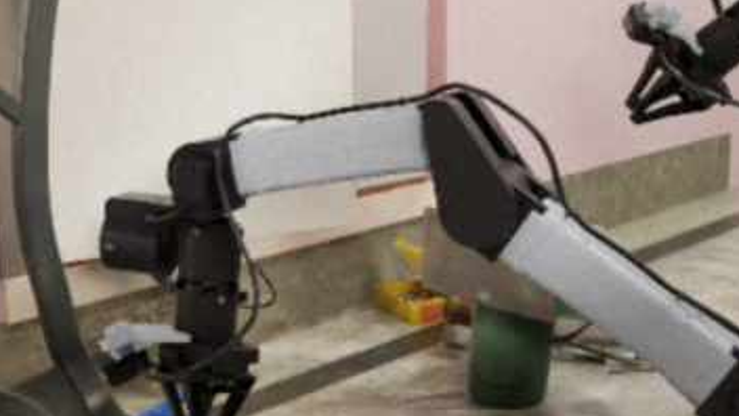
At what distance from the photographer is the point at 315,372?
158.7 centimetres

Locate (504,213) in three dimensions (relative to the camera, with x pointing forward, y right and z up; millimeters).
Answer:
(1113, 106, -5)

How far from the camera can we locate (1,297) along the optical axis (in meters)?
1.376

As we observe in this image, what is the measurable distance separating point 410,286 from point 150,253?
2.329 ft

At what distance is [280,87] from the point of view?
4.850 ft

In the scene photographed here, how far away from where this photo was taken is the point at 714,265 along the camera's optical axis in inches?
83.53

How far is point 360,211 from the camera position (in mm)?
1827

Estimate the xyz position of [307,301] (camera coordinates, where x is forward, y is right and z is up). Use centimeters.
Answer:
(177.0, -7.9, -11.9)

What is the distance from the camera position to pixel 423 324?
179.6 centimetres

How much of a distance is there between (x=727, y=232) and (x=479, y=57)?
1.983 ft

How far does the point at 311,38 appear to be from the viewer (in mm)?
1484

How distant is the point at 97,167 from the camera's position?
4.629 ft

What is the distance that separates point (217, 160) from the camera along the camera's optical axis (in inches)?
47.00

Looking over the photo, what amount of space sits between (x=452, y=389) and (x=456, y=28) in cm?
64.5

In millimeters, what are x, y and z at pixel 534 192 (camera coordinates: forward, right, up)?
(1167, 135, 12)
